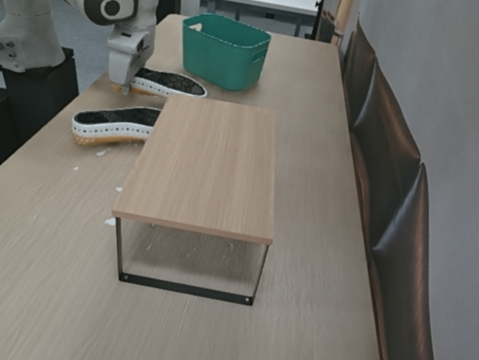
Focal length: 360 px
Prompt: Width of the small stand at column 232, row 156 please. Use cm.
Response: 19.7

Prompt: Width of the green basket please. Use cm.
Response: 24.3

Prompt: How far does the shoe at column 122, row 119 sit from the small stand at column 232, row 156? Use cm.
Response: 32.9

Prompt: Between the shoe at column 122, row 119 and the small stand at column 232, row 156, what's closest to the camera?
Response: small stand

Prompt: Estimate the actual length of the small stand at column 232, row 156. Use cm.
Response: 32.4

